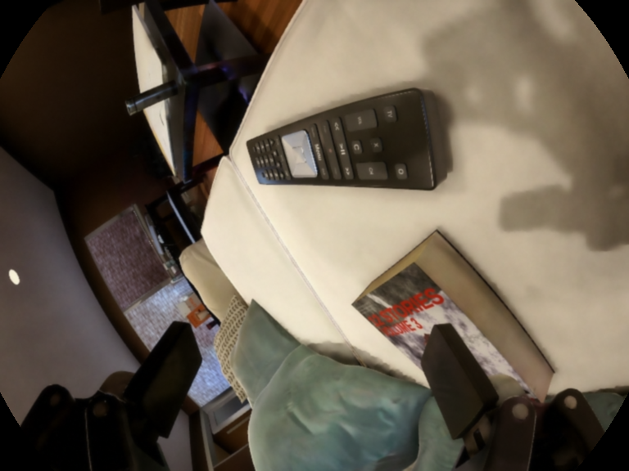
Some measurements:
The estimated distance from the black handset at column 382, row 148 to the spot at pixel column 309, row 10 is 5.2in.
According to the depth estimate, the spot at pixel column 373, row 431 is 10.9in from the camera.
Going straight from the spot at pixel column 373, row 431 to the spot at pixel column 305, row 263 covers 11.3in.
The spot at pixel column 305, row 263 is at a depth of 13.5in.
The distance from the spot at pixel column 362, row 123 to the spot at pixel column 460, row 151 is 2.0in.
